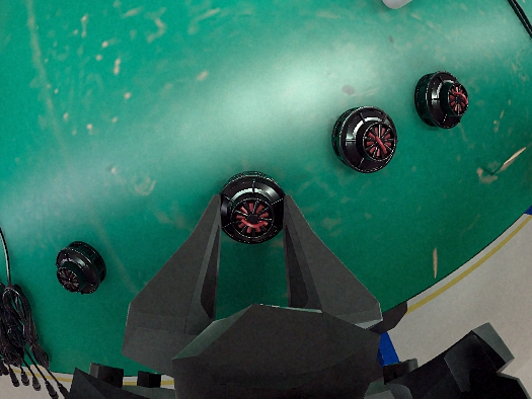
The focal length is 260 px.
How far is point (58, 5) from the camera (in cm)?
13.0
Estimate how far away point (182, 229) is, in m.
0.160
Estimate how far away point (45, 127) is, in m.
0.146
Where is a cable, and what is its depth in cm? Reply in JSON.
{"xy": [29, 327], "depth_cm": 16.2}
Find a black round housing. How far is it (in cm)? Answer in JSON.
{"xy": [249, 208], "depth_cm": 12.4}
